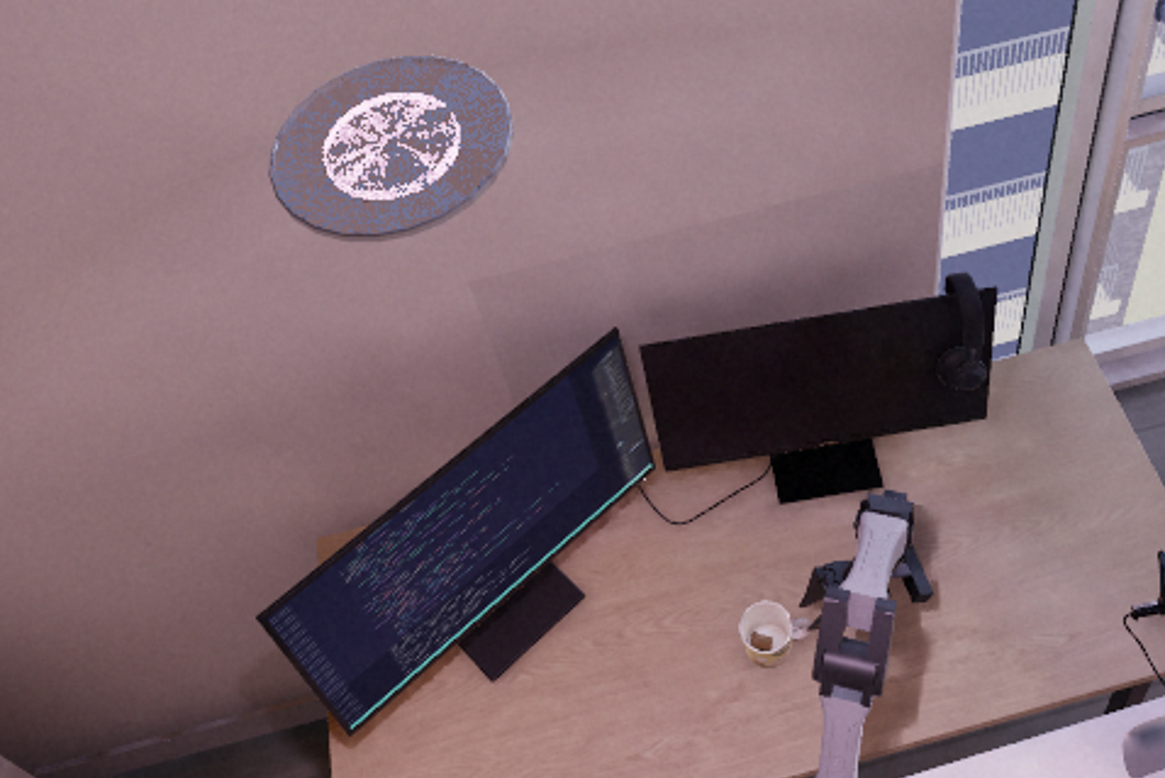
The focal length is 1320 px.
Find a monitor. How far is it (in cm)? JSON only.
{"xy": [549, 467], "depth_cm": 194.3}
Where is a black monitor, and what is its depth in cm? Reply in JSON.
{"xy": [795, 376], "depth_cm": 203.2}
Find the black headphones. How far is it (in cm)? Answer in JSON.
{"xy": [959, 362], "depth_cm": 201.2}
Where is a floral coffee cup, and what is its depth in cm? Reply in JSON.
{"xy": [773, 615], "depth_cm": 206.5}
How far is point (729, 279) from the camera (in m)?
2.032
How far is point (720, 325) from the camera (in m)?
2.118
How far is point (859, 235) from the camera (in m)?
2.024
